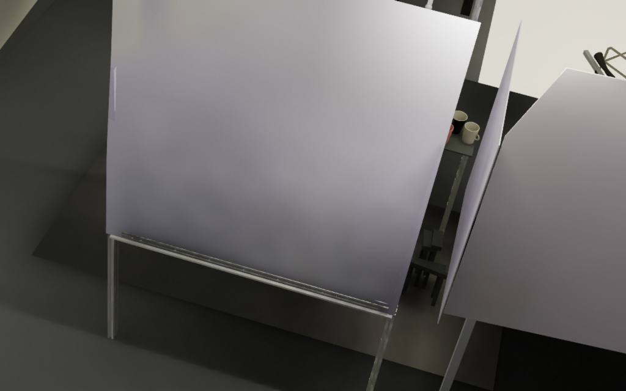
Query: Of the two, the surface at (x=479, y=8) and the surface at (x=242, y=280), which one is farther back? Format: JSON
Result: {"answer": "surface at (x=242, y=280)"}
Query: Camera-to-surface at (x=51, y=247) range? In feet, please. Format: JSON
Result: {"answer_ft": 16.9}
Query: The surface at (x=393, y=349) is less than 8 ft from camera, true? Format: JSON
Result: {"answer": false}
